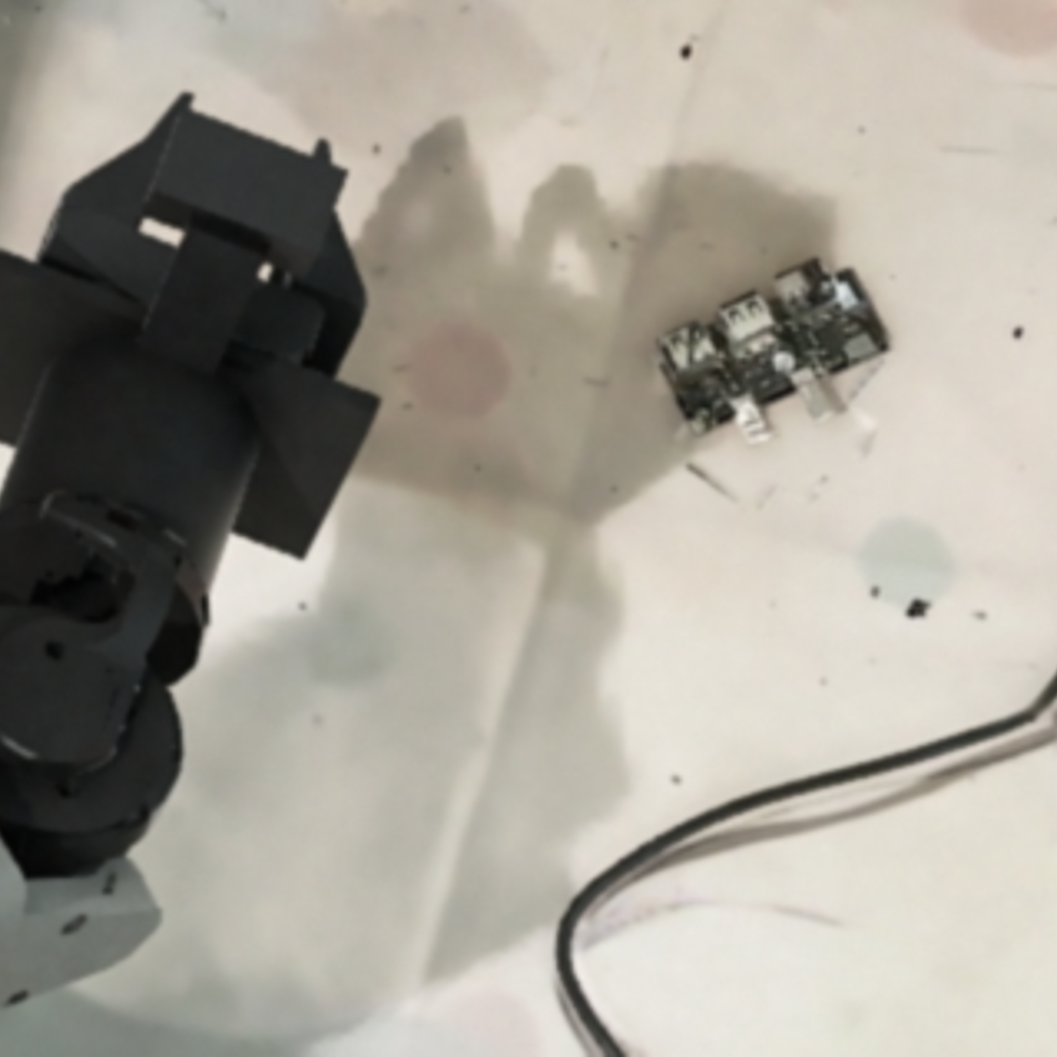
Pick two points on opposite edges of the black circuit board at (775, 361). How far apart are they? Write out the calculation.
Actual size ≈ 6.5 cm
Endpoints: (682, 411), (877, 308)
Apparent size = √((877 − 682)² + (411 − 308)²) = 221 px
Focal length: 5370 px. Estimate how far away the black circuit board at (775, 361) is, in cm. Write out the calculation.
Distance = focal length × actual size ÷ apparent size = 5370 × 6.5 ÷ 221 = 157.9 cm
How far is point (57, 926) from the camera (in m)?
1.217
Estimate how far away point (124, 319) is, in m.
1.318
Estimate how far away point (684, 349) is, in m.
1.517
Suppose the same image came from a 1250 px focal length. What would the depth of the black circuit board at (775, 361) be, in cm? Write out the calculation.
Distance = focal length × actual size ÷ apparent size = 1250 × 6.5 ÷ 221 = 36.8 cm
